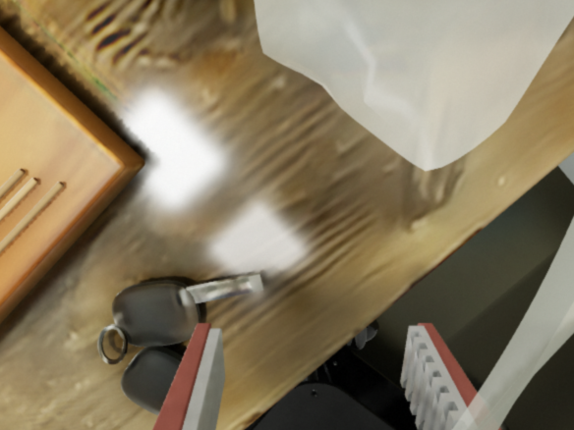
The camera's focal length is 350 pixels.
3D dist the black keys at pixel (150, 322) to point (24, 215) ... 5.8cm.
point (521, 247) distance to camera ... 88.8cm.
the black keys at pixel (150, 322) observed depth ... 13.5cm.
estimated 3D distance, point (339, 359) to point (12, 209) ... 78.3cm.
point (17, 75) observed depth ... 10.5cm.
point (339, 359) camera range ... 79.9cm.
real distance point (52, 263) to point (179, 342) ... 5.7cm.
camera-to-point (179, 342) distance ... 14.0cm.
